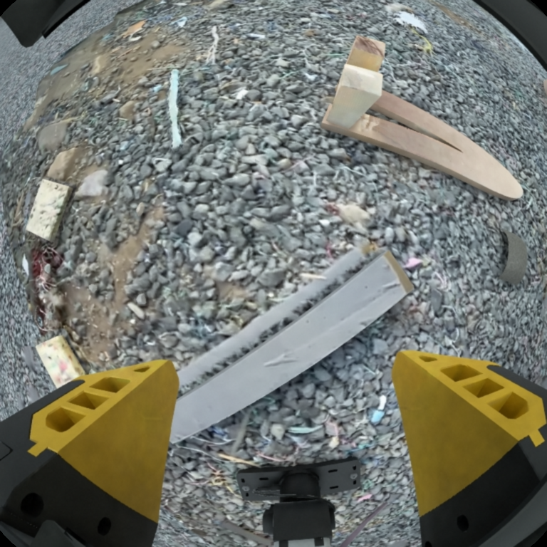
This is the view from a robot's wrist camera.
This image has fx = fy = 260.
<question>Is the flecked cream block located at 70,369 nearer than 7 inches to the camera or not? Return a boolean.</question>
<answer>False</answer>
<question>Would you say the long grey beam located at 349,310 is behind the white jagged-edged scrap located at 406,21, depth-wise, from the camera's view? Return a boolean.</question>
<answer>False</answer>
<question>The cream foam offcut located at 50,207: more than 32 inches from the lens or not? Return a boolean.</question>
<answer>False</answer>
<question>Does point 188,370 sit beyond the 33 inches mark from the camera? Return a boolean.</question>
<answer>False</answer>
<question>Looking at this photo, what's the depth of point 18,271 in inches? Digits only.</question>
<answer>15.6</answer>
